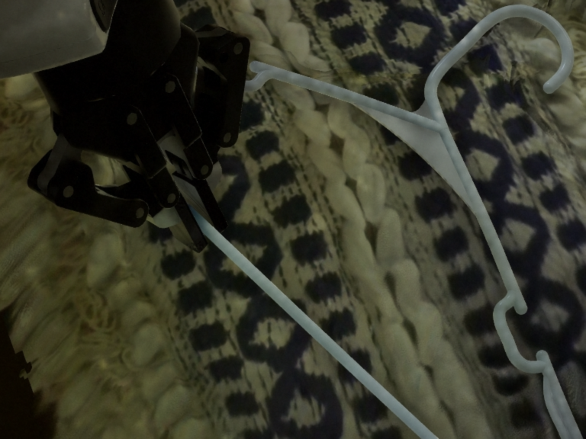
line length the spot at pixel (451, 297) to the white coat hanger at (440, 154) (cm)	7.8
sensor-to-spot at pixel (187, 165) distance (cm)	76.6
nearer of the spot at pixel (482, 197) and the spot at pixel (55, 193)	spot at pixel (55, 193)
